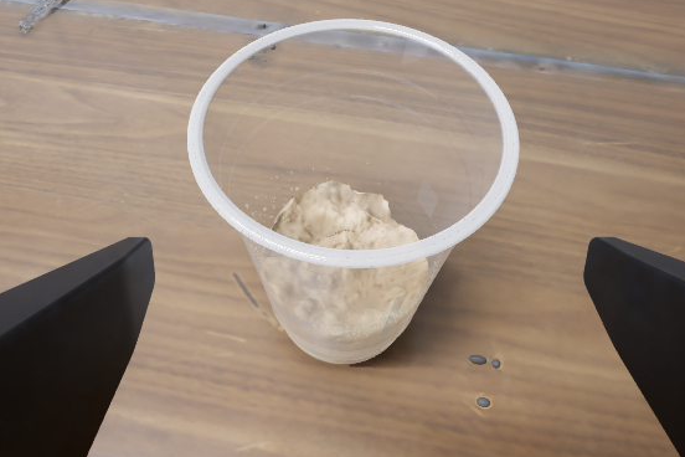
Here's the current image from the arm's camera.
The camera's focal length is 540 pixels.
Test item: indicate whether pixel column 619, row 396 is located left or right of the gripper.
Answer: right
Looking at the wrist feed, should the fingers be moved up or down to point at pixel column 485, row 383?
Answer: down
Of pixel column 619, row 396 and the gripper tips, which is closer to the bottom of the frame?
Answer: pixel column 619, row 396
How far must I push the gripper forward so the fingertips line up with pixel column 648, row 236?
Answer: about 151 mm
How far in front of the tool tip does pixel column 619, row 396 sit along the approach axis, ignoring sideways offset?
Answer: about 85 mm
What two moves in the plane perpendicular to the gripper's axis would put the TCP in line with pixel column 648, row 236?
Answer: 157 mm right, 73 mm down
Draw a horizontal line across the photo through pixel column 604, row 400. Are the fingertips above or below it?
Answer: above
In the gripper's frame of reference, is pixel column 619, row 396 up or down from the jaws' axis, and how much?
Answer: 114 mm down
